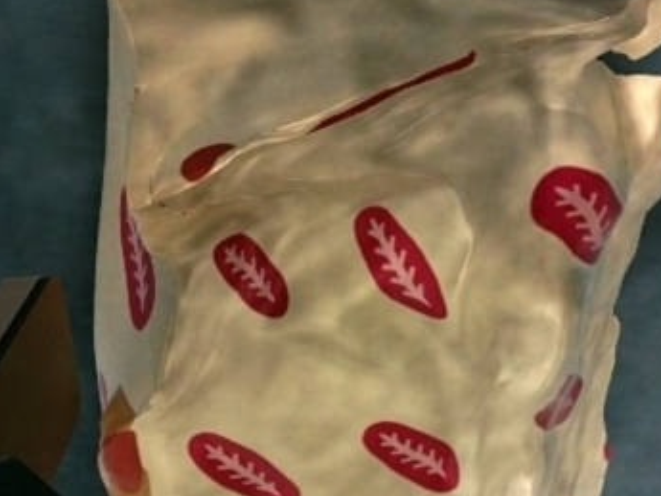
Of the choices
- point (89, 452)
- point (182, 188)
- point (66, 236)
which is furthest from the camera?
point (89, 452)

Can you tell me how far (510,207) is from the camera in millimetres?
142

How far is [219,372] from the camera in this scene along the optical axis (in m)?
0.156

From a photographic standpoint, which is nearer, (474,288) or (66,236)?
(474,288)

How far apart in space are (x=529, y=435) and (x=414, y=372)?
0.026 m

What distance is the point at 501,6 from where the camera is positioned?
0.448 ft

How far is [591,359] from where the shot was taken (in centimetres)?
18.4

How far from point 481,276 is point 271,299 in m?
0.029

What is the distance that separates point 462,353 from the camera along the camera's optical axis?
15.6 centimetres

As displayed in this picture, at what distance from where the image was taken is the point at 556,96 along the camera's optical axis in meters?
0.140

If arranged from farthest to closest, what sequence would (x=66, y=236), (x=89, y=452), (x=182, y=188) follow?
(x=89, y=452) → (x=66, y=236) → (x=182, y=188)

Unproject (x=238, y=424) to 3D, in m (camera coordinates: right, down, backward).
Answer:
(-0.013, 0.026, -0.161)

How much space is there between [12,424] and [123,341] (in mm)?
39

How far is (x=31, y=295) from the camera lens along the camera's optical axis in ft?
0.454

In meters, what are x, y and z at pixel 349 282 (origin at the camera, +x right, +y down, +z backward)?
(0.003, 0.005, -0.148)

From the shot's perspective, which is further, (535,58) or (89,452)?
(89,452)

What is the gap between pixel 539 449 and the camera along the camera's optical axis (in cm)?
17.4

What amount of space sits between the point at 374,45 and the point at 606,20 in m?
0.029

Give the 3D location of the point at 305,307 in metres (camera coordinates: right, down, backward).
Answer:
(-0.003, 0.008, -0.150)

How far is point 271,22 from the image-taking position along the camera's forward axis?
13.4 centimetres

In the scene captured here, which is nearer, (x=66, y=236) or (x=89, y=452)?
(x=66, y=236)

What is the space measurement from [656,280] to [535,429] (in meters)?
0.032

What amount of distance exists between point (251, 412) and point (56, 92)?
2.09 inches
